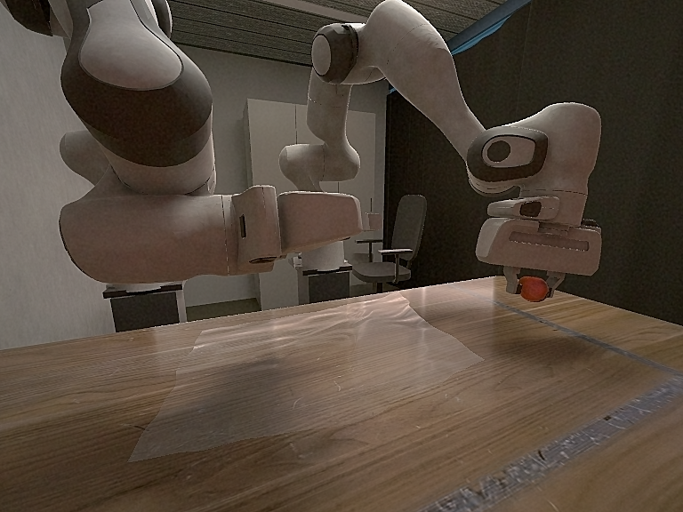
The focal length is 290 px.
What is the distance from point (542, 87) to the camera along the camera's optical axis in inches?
70.35

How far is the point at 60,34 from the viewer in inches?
17.37

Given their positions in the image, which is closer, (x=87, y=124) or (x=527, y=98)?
(x=87, y=124)

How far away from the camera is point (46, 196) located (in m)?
1.261

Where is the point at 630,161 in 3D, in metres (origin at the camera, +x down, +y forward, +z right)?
(-0.473, 1.429, 1.447)

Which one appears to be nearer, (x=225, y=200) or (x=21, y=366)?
(x=225, y=200)

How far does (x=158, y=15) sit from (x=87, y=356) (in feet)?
1.847

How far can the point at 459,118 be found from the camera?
1.870 ft

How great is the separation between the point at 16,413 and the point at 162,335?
19.3 cm

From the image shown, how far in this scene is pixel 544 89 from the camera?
1.775 meters

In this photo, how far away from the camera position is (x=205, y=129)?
24.8 centimetres

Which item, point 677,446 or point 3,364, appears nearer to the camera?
point 677,446

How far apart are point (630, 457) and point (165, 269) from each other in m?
0.466

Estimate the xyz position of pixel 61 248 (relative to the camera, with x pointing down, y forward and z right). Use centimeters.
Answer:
(-3.5, 133.4, -130.4)

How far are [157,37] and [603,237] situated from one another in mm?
2070

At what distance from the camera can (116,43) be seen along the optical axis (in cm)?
20.7

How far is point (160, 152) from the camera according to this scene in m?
0.231

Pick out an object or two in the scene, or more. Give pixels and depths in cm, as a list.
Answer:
- translucent sheet (330, 384): 36.9 cm
